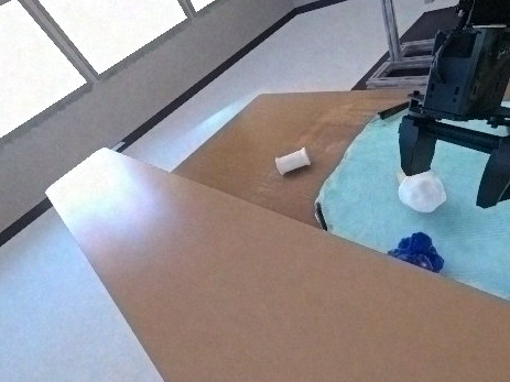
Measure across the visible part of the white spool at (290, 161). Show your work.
True size: about 5.1 cm
Edge pixels: (277, 166), (308, 155)
Size in the image = sqrt((308 - 277)^2 + (166 - 155)^2) = 33 px
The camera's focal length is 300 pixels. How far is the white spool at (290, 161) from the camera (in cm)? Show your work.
Depth = focal length * true size / size in the image = 300 * 5.1 / 33 = 46.4 cm
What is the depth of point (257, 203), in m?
0.47
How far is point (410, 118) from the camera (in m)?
0.23
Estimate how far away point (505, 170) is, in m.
0.19
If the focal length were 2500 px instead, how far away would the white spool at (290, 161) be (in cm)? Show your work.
Depth = focal length * true size / size in the image = 2500 * 5.1 / 33 = 386.4 cm
